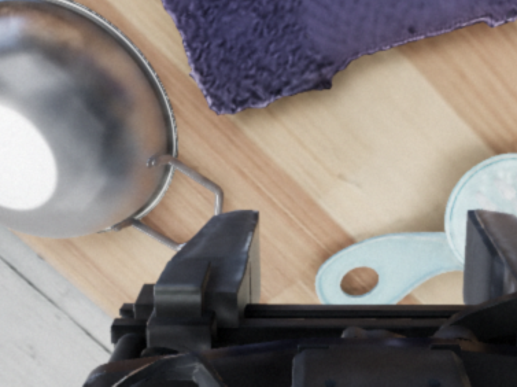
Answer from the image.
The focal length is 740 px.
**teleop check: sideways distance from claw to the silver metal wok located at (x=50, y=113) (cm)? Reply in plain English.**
The lateral shift required before the jaws line up with the silver metal wok located at (x=50, y=113) is 9.5cm left.

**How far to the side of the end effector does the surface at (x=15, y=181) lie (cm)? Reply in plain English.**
Compared with the fingertips, the surface at (x=15, y=181) sits off to the side by 11.1cm left.

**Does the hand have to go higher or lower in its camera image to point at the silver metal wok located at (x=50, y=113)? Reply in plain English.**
Per the wrist feed, pointing the jaws at the silver metal wok located at (x=50, y=113) needs a move up.

